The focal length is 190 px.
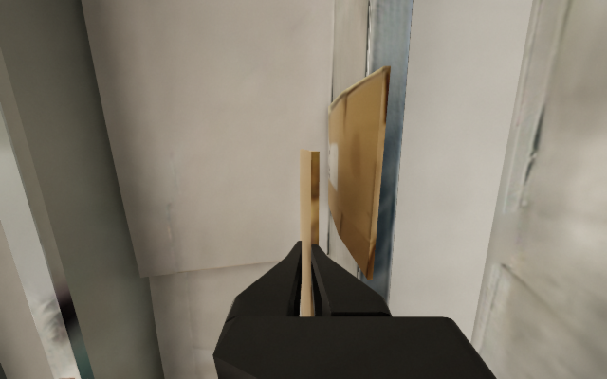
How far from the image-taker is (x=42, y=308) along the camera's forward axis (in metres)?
0.23

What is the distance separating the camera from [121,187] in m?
0.33

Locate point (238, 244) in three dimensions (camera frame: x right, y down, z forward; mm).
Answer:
(-137, 117, 395)

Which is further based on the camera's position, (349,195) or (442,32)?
(442,32)

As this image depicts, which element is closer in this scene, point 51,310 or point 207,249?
point 51,310

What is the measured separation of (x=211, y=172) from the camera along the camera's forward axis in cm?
35.5

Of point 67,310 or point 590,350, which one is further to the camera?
point 590,350

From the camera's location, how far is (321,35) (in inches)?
13.22

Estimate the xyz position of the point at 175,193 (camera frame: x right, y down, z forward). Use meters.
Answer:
(-0.239, 0.008, 0.351)

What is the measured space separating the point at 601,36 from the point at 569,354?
0.53 metres

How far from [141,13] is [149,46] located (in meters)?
0.05

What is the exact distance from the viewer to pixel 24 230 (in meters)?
0.21

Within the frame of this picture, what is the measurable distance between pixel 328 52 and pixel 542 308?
2.094ft

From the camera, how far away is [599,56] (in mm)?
287

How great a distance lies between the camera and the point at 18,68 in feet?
0.72

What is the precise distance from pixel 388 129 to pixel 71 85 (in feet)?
1.43

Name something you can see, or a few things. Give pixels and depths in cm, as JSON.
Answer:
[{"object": "flat carton", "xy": [356, 137], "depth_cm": 19.4}]

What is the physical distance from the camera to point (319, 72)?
0.35 metres
